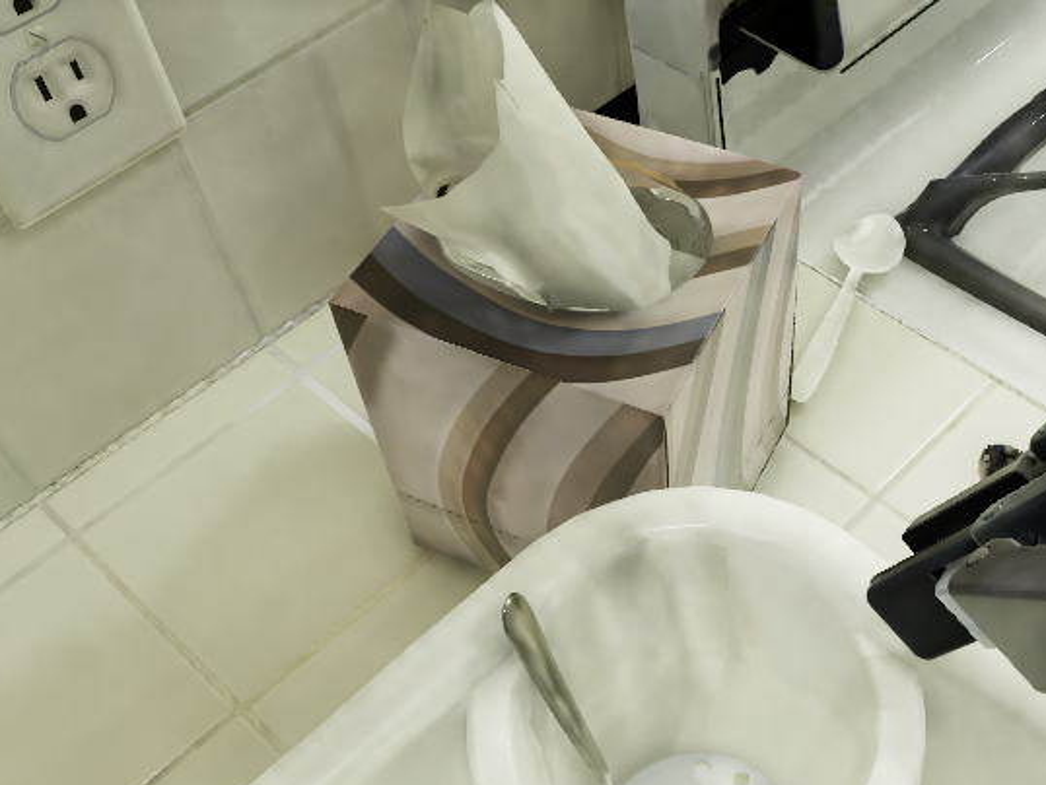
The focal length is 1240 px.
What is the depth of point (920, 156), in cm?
61.6
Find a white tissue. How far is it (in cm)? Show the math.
Location: (537, 230)
Opposite edges: (428, 232), (580, 123)
Apparent size = √((580 - 428)² + (232 - 123)²) = 187 px
Physical size ≈ 5.0 cm
Depth = focal length · physical size / apparent size = 1240 · 5.0 / 187 = 33.2 cm
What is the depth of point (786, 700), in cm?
37.7
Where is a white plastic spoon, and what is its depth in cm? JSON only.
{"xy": [866, 247], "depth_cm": 57.0}
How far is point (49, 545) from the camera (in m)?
0.481
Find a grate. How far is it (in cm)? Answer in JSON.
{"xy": [1037, 119], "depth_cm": 61.2}
